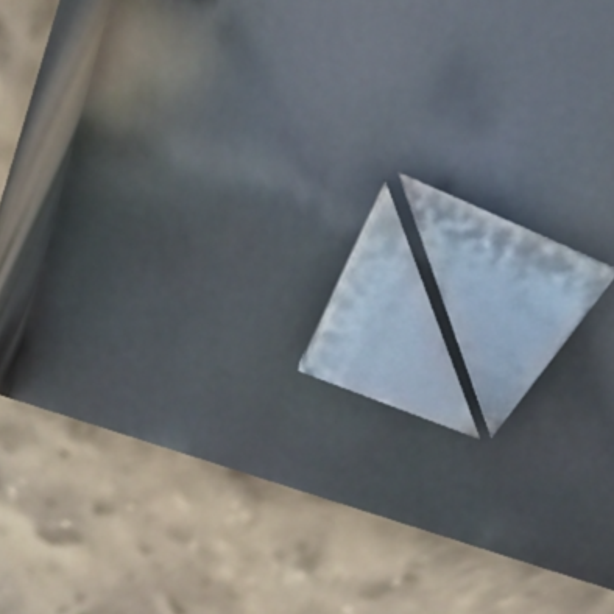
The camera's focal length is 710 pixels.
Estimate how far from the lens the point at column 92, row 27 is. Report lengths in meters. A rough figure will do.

~0.09 m

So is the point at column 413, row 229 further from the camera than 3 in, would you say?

yes

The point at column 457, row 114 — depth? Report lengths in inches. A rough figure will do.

~4 in

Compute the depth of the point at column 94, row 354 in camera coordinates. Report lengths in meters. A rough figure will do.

~0.11 m

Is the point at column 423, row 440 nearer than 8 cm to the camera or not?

no

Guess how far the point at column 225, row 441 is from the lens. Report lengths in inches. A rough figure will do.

~5 in

